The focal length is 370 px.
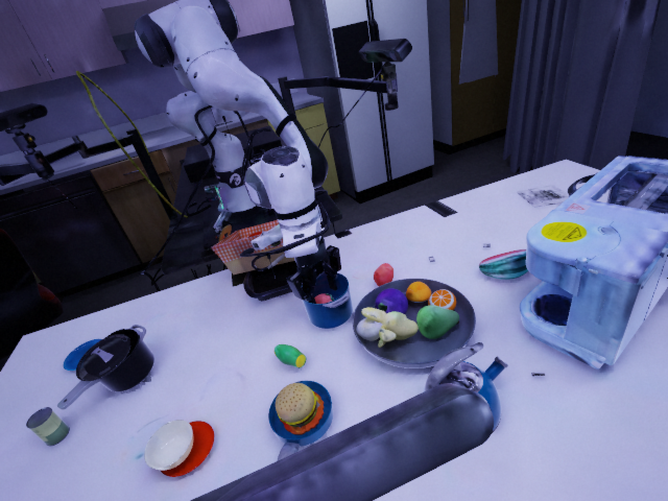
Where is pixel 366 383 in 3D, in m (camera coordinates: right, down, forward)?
(0.062, 0.251, 0.690)

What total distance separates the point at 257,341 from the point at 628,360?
0.715 meters

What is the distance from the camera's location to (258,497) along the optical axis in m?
0.165

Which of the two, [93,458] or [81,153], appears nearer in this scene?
[93,458]

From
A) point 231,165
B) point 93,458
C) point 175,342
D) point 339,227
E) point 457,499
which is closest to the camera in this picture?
point 457,499

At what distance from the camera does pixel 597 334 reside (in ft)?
1.916

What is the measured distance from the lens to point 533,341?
2.286 feet

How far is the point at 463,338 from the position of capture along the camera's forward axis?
722 millimetres

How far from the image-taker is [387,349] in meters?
0.742

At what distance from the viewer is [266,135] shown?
76.04 inches

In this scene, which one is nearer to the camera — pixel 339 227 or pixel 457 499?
pixel 457 499

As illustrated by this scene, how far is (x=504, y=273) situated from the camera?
83.2cm

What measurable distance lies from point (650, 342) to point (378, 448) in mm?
724

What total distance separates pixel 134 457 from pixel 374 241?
76.8 cm

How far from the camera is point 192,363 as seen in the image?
82.1 cm

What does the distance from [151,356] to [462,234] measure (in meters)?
0.857

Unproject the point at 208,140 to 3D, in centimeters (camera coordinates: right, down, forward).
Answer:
(-38.4, -33.6, 111.6)
